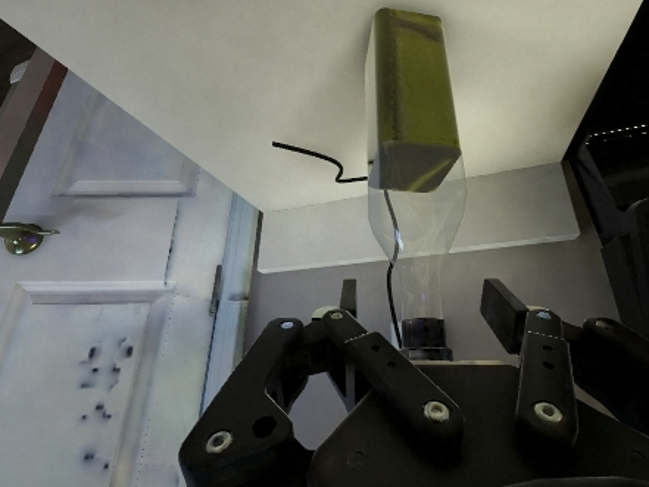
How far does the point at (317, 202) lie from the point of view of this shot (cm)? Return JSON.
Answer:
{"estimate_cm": 51.8}
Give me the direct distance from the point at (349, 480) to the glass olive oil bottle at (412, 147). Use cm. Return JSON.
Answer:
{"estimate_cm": 17.1}
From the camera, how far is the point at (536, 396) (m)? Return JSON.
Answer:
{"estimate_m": 0.063}
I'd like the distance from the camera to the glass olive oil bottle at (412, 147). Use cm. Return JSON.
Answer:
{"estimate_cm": 18.0}
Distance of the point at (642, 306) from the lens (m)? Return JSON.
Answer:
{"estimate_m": 0.238}
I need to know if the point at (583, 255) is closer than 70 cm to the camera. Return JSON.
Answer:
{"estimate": true}
